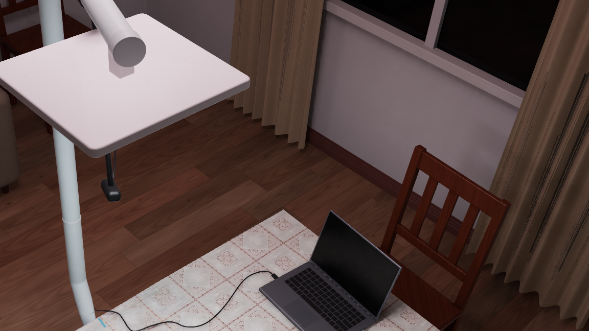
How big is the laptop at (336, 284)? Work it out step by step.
Real size ≈ 35.2 cm
Endpoints: (297, 328), (373, 243)
Apparent size = √((373 − 297)² + (328 − 243)²) = 114 px
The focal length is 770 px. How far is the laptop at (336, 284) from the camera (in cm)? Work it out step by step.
Distance = focal length × real size ÷ apparent size = 770 × 35.2 ÷ 114 = 237.8 cm
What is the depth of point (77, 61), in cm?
132.4
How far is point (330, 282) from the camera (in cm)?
252.3
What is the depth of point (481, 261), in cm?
277.4
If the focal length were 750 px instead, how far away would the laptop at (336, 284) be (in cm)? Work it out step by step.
Distance = focal length × real size ÷ apparent size = 750 × 35.2 ÷ 114 = 231.6 cm
